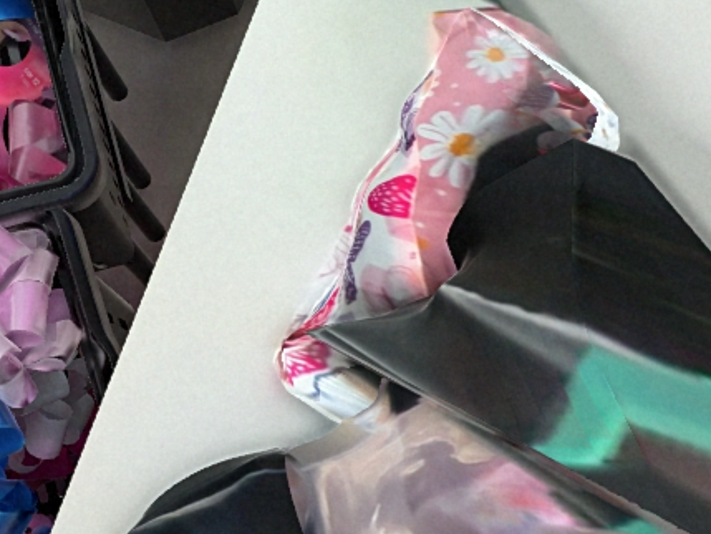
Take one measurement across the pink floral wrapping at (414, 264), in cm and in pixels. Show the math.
Physical span: about 18.9 cm
Edges: (318, 410), (552, 59)
Span in pixels = sqrt((552 - 318)^2 + (410 - 59)^2) = 422 px
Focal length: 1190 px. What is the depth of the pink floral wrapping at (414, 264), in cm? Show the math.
Distance = focal length * physical span / span in pixels = 1190 * 18.9 / 422 = 53.3 cm
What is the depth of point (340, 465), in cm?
48.9
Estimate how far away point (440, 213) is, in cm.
51.2
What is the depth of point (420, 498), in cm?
47.6
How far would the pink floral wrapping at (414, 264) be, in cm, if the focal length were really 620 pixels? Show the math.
Distance = focal length * physical span / span in pixels = 620 * 18.9 / 422 = 27.8 cm
